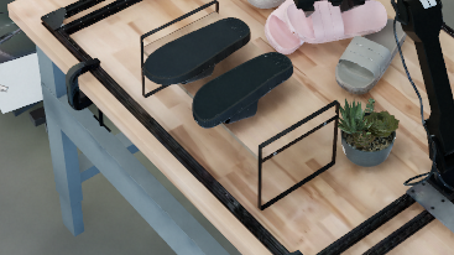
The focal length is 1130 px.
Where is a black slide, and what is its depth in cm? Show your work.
Location: (223, 37)
Endpoints: (147, 77), (251, 31)
Size in pixels = sqrt((251 - 147)^2 + (77 - 31)^2) = 114 px
Actual size ≈ 23.7 cm
Depth = focal length * actual size / size in pixels = 1130 * 23.7 / 114 = 234.9 cm
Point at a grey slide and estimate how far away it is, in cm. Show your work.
Location: (371, 48)
Endpoints: (350, 42), (388, 67)
Size in pixels = sqrt((388 - 350)^2 + (67 - 42)^2) = 45 px
Actual size ≈ 10.3 cm
Depth = focal length * actual size / size in pixels = 1130 * 10.3 / 45 = 258.6 cm
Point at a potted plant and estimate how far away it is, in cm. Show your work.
Location: (365, 133)
Endpoints: (354, 163), (371, 111)
Size in pixels = sqrt((371 - 354)^2 + (163 - 111)^2) = 55 px
Actual size ≈ 11.5 cm
Depth = focal length * actual size / size in pixels = 1130 * 11.5 / 55 = 236.3 cm
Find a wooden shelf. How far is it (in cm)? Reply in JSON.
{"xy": [286, 125], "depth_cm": 223.3}
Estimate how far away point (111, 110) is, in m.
2.449
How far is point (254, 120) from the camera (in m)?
2.239
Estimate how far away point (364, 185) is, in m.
2.314
